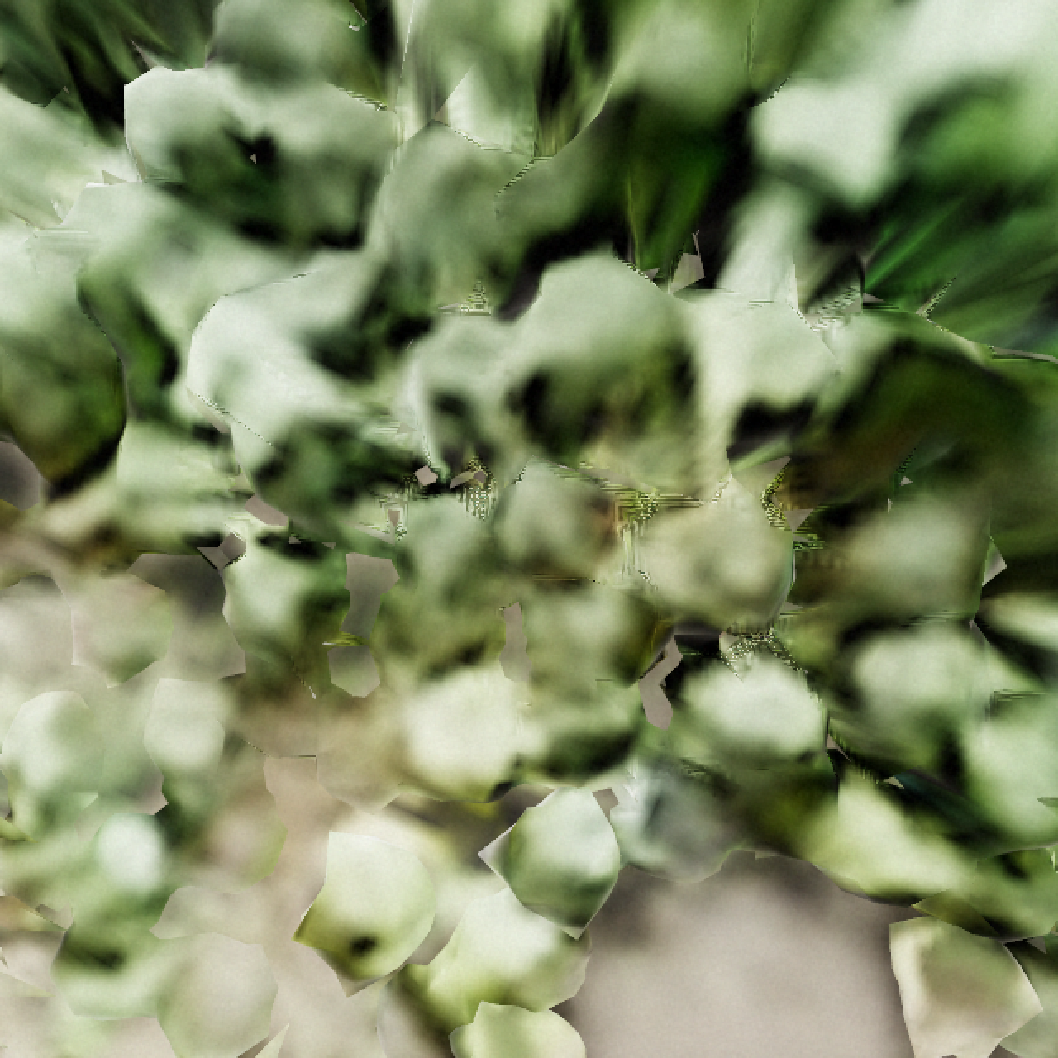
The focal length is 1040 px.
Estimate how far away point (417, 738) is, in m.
0.10
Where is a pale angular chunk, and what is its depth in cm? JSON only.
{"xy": [946, 997], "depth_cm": 9.5}
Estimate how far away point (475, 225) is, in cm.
8.6
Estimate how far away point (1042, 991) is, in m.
0.10
